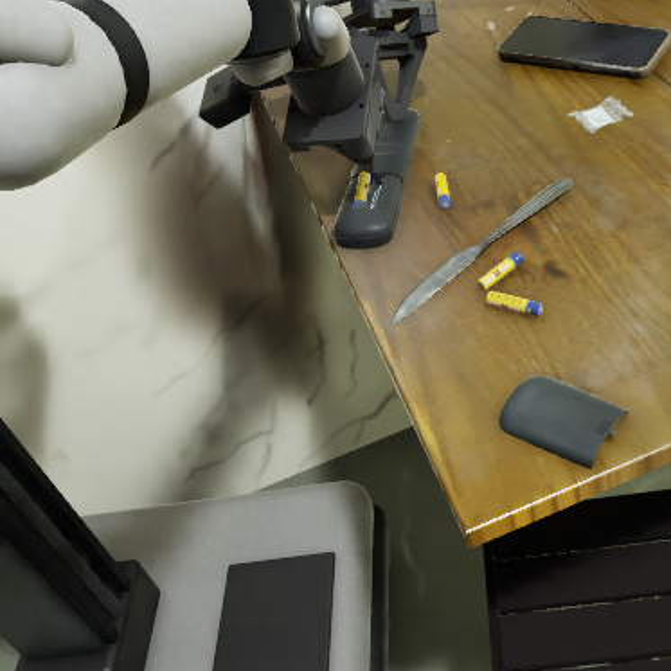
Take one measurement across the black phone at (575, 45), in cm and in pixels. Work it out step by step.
Physical size ≈ 17.2 cm
Edge pixels: (505, 38), (663, 55)
Size in pixels = √((663 - 505)² + (55 - 38)²) = 159 px
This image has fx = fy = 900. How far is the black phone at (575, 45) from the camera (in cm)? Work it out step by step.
Depth = focal length · physical size / size in pixels = 900 · 17.2 / 159 = 97.4 cm
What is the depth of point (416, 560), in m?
1.42
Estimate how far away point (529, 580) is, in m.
0.86
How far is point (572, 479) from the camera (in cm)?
56.9
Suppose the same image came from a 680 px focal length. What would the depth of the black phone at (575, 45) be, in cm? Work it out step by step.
Depth = focal length · physical size / size in pixels = 680 · 17.2 / 159 = 73.6 cm
